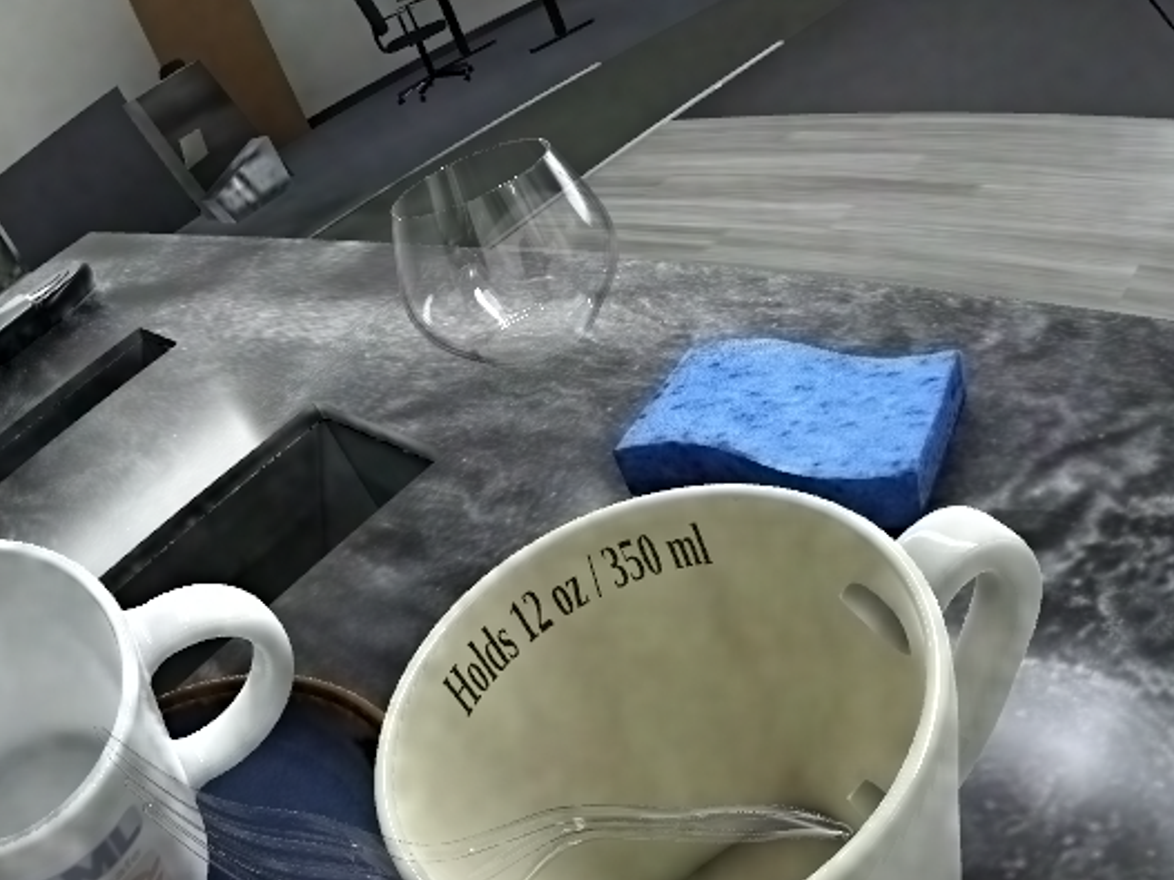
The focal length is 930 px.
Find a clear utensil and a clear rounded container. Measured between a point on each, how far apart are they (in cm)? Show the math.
Clear utensil: at (312, 872), depth ≈ 9.7 cm
Clear rounded container: at (537, 268), depth ≈ 43.0 cm
Offset across the image ≈ 12.2 cm
Depth offset = 43.0 − 9.7 = 33.3 cm
Total distance = √(offset across the image² + depth offset²) = √(12.2² + 33.3²) = 35.5 cm
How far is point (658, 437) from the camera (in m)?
0.343
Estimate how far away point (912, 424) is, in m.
0.301
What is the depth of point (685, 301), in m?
0.481
